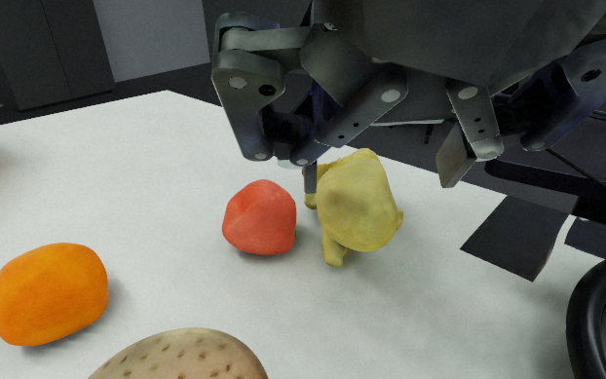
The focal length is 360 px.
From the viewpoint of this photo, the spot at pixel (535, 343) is 19.3 cm away.
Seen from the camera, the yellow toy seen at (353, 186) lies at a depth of 21.0 cm.
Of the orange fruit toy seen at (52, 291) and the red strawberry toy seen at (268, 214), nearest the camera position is the orange fruit toy.
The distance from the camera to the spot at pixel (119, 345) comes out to 19.7 cm.
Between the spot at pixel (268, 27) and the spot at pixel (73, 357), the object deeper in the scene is the spot at pixel (73, 357).
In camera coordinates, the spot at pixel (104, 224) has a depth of 29.7 cm.
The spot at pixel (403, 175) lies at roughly 36.5 cm from the camera.
